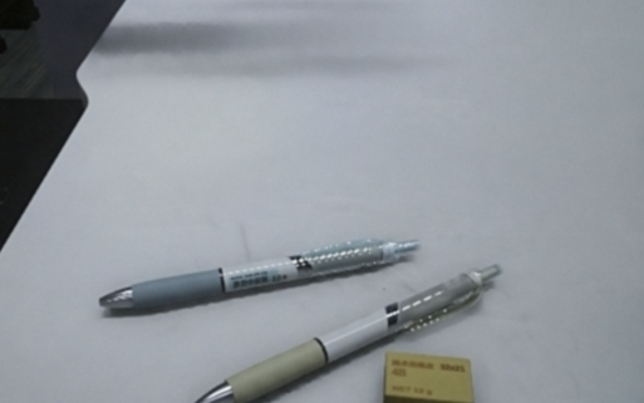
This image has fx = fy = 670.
the yellow eraser at (431, 393)/the blue-grey grip pen at (311, 260) closer to camera: the yellow eraser
greater camera distance (the spot at (399, 156), the beige grip pen at (379, 319)): the spot at (399, 156)
the blue-grey grip pen at (311, 260)–the yellow eraser at (431, 393) distance: 9 centimeters
the spot at (482, 171) / the beige grip pen at (379, 319) distance: 14 centimeters
more remote of the spot at (118, 28) and the spot at (482, 171): the spot at (118, 28)
further back: the spot at (84, 123) or the spot at (160, 21): the spot at (160, 21)
the spot at (606, 23) z distance from camera: 56 centimeters
